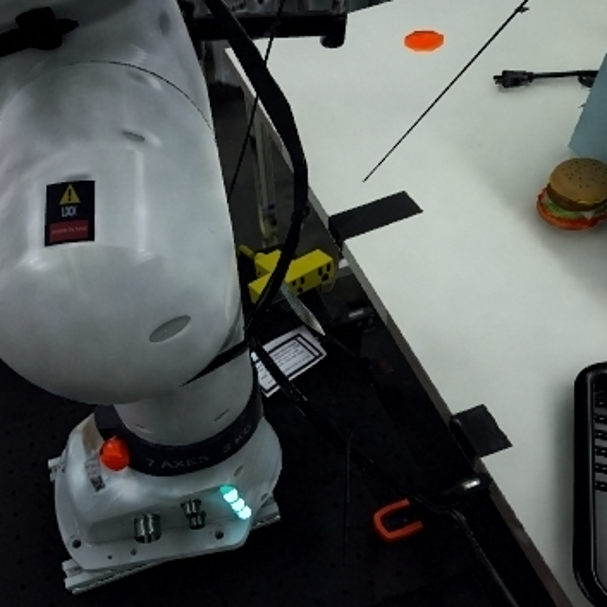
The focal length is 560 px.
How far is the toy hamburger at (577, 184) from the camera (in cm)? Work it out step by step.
Physical size ≈ 8.1 cm
Opposite edges: (569, 230), (583, 158)
Size in pixels = √((583 - 569)² + (230 - 158)²) = 73 px
Depth = focal length · physical size / size in pixels = 560 · 8.1 / 73 = 62.1 cm
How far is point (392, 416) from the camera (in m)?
1.408
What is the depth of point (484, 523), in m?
1.229
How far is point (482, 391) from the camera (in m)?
0.563
